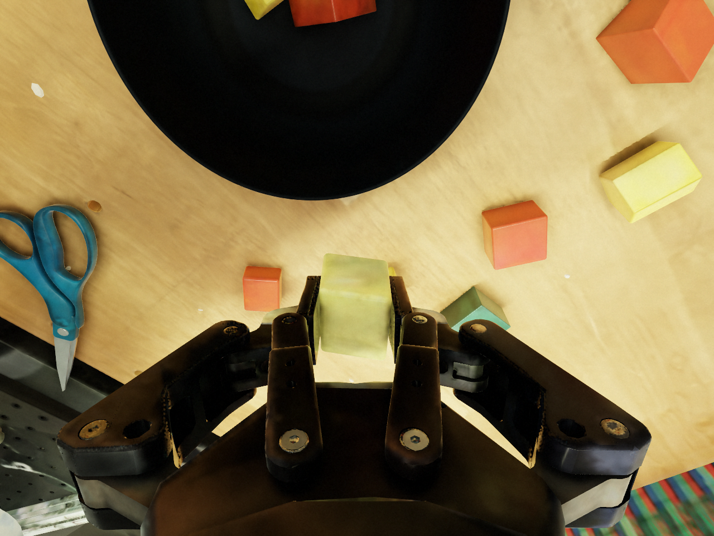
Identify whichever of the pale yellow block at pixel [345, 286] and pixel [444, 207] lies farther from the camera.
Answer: pixel [444, 207]
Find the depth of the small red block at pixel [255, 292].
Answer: 30.9cm
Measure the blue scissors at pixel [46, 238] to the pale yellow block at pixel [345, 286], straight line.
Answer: 25.3cm
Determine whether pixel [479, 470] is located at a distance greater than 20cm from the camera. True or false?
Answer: false
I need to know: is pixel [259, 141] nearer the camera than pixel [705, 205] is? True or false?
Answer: true
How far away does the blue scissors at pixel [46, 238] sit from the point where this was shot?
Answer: 28.6cm
